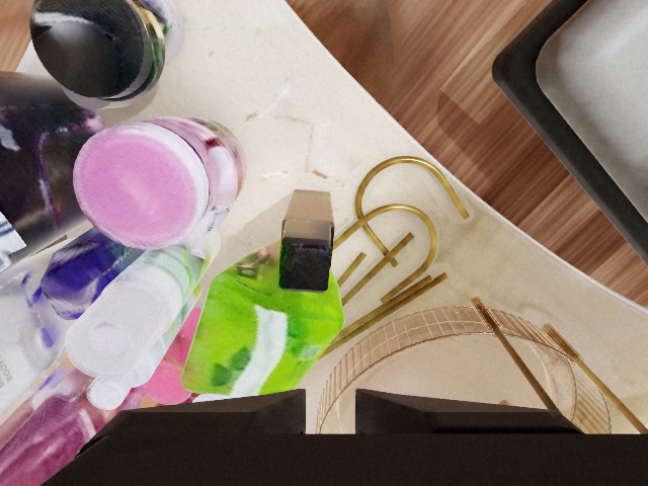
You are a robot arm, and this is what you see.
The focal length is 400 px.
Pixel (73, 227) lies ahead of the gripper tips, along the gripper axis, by 140 mm.
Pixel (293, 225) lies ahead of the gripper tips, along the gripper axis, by 112 mm.
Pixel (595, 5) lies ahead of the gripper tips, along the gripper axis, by 262 mm.
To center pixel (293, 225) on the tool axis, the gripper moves 20 mm to the left and 54 mm up.
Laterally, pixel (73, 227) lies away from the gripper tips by 164 mm to the left.
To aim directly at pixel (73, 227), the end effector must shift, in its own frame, up.
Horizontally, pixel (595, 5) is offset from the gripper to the right.
